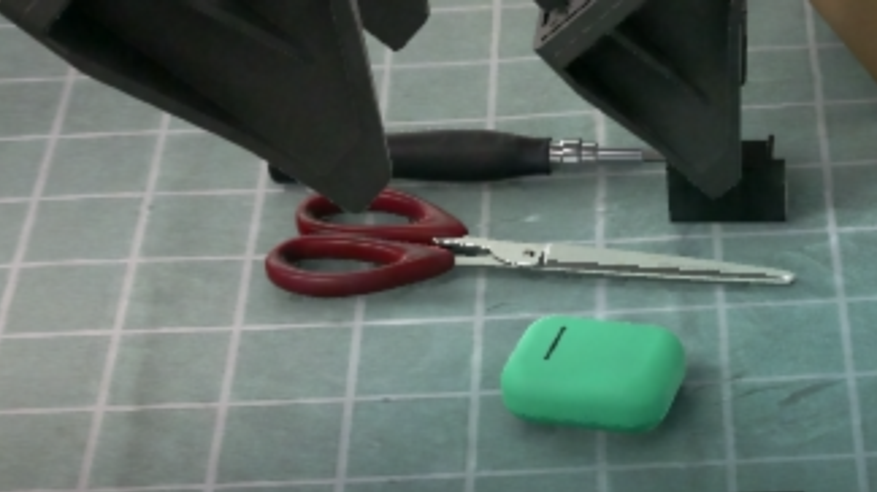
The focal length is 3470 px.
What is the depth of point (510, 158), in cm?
118.0
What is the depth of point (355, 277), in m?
1.122
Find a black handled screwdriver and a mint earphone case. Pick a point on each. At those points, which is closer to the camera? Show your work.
Black handled screwdriver: pixel (453, 155), depth ≈ 117.9 cm
Mint earphone case: pixel (591, 382), depth ≈ 104.3 cm
Compare the depths: 104.3 < 117.9
Closer to the camera: mint earphone case
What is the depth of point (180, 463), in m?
1.046
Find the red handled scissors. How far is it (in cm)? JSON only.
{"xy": [412, 241], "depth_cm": 114.7}
